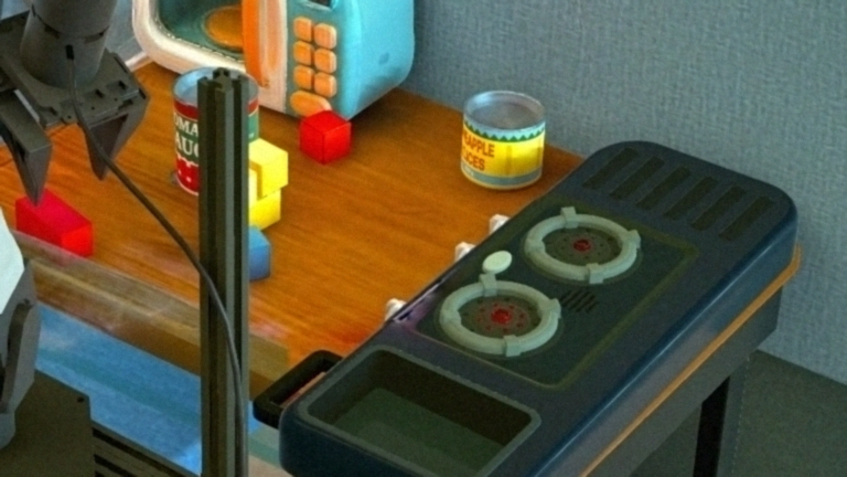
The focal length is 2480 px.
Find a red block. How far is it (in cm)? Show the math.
Position in the image: (331, 137)
Endpoints: (325, 110), (325, 164)
Apparent size = 164 − 110 = 54 px
True size ≈ 4.6 cm
Distance from the camera = focal length × true size ÷ apparent size = 2480 × 4.6 ÷ 54 = 211.3 cm
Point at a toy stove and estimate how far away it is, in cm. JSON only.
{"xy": [590, 351], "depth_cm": 172.7}
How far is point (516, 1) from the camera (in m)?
1.995
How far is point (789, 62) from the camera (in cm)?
186.9
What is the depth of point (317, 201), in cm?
195.0
